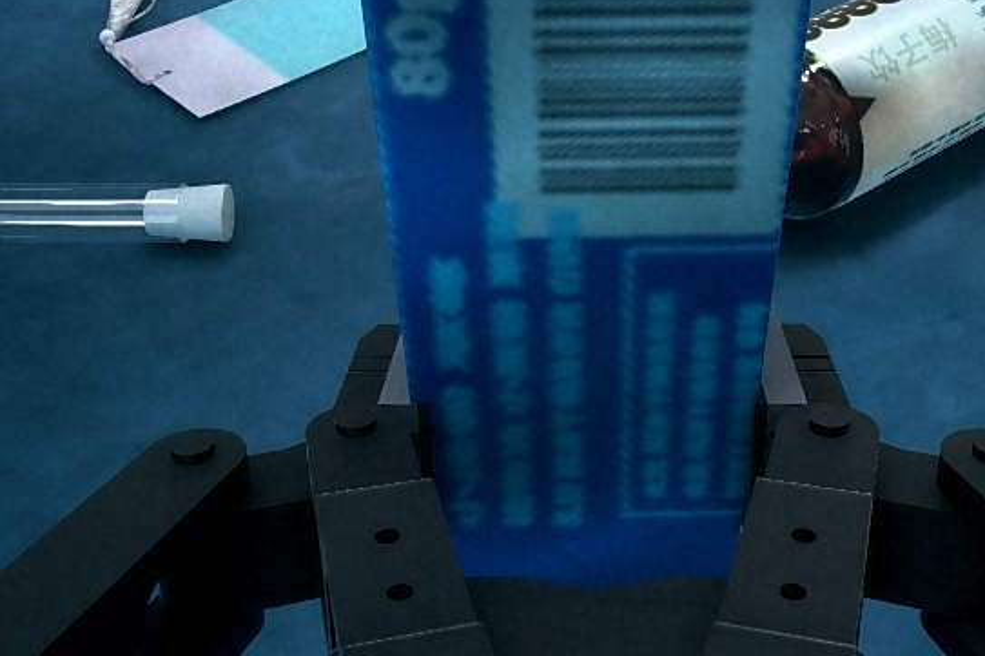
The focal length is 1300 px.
<question>Is the white stopper's width bigger than 0.9 cm? Answer yes or no.</question>
<answer>yes</answer>
<question>How far off is the dark brown bottle seen at <920, 75> from the white stopper seen at <211, 221> (cm)?</question>
<answer>24.8 cm</answer>
<question>How far is the dark brown bottle from where the picture was taken (cm)?</question>
<answer>44.9 cm</answer>
